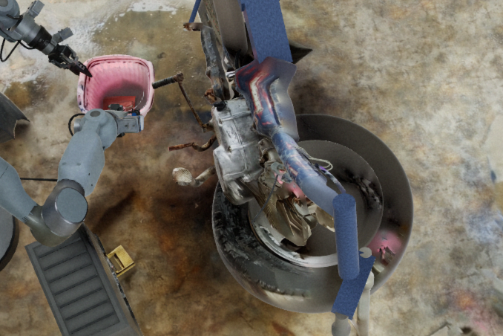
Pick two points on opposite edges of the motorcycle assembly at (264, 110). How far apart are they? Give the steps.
Actual span ~ 32.0 cm
Edges: (215, 170), (295, 74)
Span in the image = sqrt((295 - 215)**2 + (170 - 74)**2) = 125 px
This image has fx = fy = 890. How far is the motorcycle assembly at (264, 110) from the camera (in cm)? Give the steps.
Depth = focal length * actual span / span in the image = 890 * 32.0 / 125 = 227.8 cm
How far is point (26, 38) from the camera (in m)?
2.48
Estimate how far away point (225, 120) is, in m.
2.29
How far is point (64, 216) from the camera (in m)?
1.97
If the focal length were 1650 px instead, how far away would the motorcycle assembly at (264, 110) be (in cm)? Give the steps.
Depth = focal length * actual span / span in the image = 1650 * 32.0 / 125 = 422.4 cm
